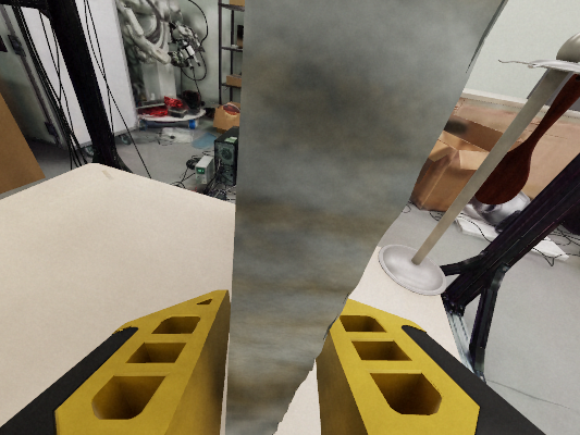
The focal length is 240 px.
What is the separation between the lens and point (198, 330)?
0.06m

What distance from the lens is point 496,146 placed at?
39.5 cm

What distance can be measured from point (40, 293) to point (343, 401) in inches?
20.85

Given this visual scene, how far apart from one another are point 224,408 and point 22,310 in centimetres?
34.5

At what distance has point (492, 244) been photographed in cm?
110.9

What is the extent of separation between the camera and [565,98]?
0.37 meters

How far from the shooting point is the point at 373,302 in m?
0.47

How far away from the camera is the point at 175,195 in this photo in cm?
63.0

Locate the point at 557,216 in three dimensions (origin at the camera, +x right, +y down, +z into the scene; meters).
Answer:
(0.951, -0.002, 0.928)

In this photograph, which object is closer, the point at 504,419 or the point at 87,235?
the point at 504,419

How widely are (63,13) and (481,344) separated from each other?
7.383 feet

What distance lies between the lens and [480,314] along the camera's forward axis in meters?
1.10

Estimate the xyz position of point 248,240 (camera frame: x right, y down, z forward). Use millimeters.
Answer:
(-6, 3, 33)

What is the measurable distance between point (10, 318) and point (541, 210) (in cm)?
147.0

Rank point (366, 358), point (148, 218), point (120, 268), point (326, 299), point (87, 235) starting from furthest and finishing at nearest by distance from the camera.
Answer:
point (148, 218)
point (87, 235)
point (120, 268)
point (366, 358)
point (326, 299)

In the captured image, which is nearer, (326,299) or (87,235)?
(326,299)

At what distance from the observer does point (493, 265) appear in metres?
1.10
